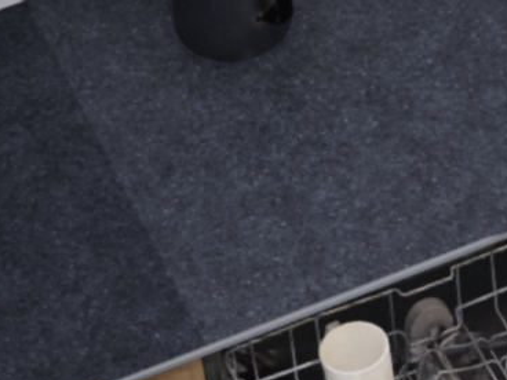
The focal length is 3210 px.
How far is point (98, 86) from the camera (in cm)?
399.8
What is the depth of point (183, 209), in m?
3.87
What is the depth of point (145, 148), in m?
3.93
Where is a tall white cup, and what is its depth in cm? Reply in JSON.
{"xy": [353, 371], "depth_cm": 398.1}
